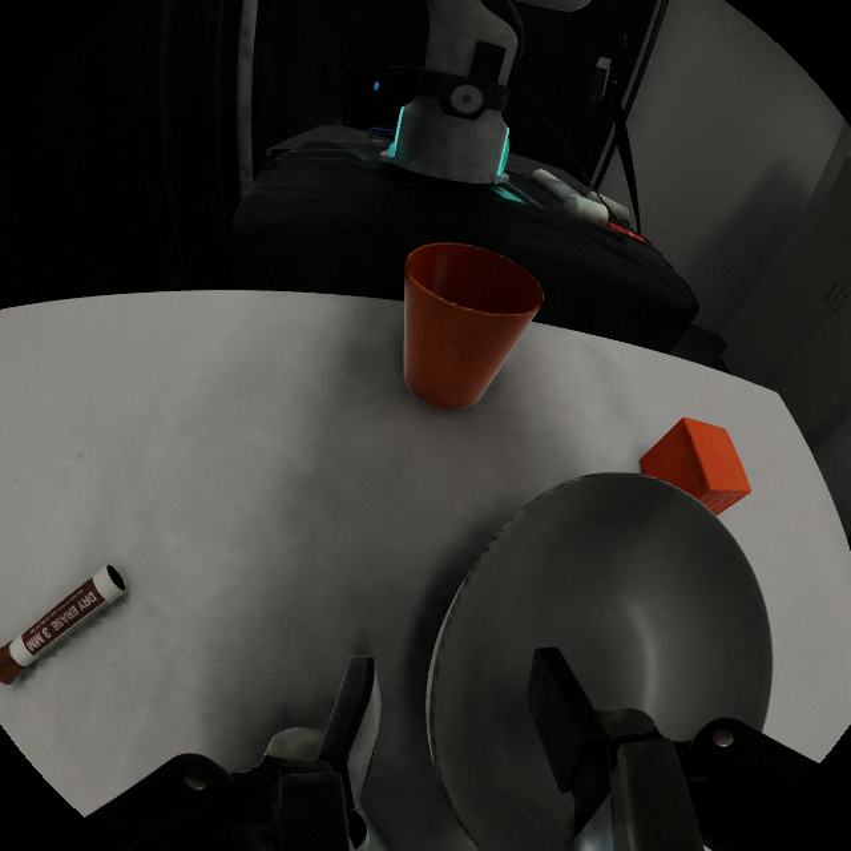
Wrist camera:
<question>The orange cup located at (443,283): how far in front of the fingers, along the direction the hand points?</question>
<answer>The axial distance from the jaws to the orange cup located at (443,283) is 14.4 cm.</answer>
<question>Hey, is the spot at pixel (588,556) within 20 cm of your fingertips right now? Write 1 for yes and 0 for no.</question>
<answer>1</answer>
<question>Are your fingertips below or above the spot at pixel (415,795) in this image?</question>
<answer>The fingertips appear above the spot at pixel (415,795) in the image.</answer>
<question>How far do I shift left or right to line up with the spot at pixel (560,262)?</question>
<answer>The arm's lateral step to align the jaws with the spot at pixel (560,262) is 13.0 cm to the right.</answer>
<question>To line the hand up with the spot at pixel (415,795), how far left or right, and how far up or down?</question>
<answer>Pointing the fingers straight at the spot at pixel (415,795) calls for a shift of 1.3 cm to the left and 9.4 cm down.</answer>
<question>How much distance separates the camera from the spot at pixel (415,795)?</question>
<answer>Seen from the camera, the spot at pixel (415,795) lies at a depth of 9.7 cm.</answer>
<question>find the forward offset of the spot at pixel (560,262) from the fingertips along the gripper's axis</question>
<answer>The gripper's remaining advance to be level with the spot at pixel (560,262) is 25.0 cm.</answer>
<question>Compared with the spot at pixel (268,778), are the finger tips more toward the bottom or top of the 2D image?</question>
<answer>The finger tips are closer to the top edge than the spot at pixel (268,778).</answer>
